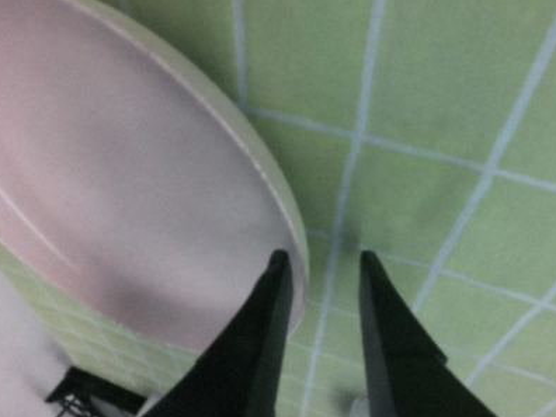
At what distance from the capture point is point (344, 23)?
83mm

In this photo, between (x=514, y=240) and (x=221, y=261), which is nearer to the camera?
(x=514, y=240)

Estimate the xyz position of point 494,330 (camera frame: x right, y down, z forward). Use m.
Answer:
(0.092, 0.052, 0.124)

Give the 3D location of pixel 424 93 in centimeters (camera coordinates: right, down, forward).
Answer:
(4.1, -3.1, 8.3)

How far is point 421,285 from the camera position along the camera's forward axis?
0.414 feet

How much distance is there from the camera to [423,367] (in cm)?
6.8

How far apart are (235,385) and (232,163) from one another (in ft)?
0.25

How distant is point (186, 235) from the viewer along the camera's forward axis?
16.5 centimetres

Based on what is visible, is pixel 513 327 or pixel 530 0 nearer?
pixel 530 0

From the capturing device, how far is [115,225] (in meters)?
0.18

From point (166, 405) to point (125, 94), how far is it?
4.03 inches

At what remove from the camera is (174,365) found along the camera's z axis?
30.4cm

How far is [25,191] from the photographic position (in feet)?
0.65

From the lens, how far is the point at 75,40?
0.394ft

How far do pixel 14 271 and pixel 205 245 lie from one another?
0.23 meters

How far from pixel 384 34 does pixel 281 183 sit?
0.05 m

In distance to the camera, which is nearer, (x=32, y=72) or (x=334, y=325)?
(x=32, y=72)
